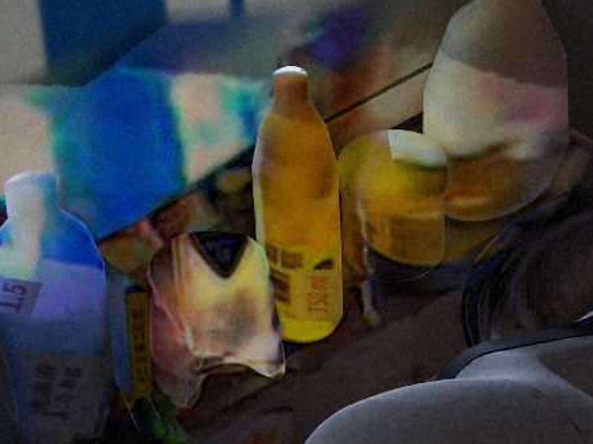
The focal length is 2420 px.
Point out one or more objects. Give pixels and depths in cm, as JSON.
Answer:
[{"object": "large bottle", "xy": [32, 264], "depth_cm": 174.6}, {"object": "yellow bottle", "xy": [315, 272], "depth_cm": 191.2}, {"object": "yellow jar", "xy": [405, 238], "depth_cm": 197.9}]

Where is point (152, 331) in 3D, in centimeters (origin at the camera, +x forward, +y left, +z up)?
(188.2, 11.1, -8.5)

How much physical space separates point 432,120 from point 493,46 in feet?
0.275

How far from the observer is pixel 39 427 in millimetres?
1835

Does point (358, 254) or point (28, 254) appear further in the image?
point (358, 254)

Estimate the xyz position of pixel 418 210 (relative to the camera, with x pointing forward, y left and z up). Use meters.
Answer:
(1.967, -0.100, 0.009)

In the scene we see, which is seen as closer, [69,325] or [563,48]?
[69,325]

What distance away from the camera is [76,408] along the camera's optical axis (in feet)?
6.012

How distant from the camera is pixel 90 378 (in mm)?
1824

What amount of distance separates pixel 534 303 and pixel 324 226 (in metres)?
0.278

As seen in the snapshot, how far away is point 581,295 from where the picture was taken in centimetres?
212.7

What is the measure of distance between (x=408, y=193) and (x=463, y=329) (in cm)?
11.9

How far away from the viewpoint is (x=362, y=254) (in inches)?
78.76

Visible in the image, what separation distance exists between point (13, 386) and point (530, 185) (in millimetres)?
504

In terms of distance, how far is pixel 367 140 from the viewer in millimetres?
2007

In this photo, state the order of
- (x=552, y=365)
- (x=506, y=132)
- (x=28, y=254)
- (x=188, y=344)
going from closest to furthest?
(x=552, y=365)
(x=28, y=254)
(x=188, y=344)
(x=506, y=132)

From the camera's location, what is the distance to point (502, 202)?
2.057 metres

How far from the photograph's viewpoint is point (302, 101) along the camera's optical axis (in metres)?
1.839
